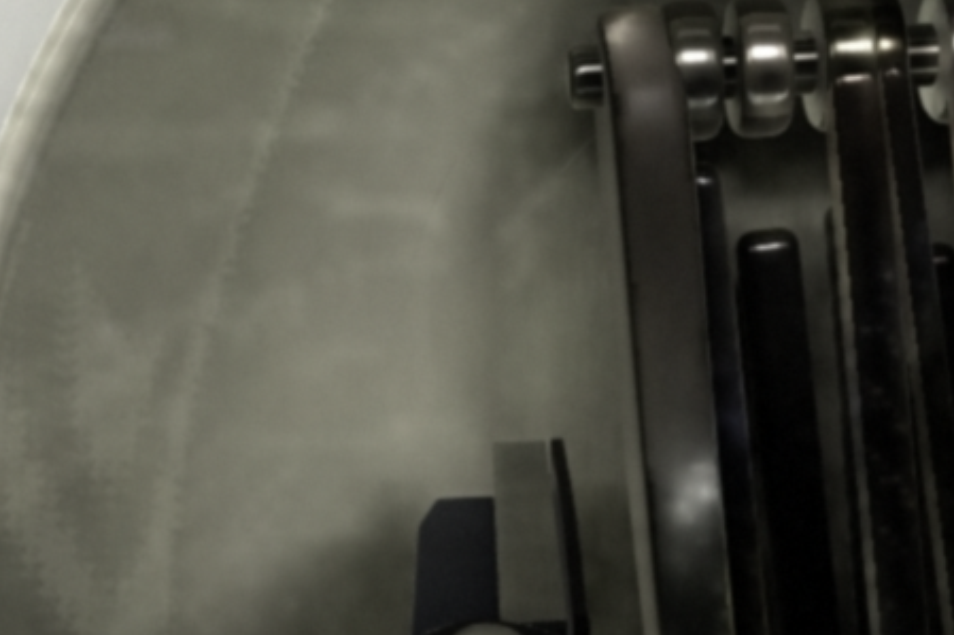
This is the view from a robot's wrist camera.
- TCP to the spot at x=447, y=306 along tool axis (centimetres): 2.0
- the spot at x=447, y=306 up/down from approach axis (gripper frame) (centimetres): 1.5 up
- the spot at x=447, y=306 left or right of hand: left
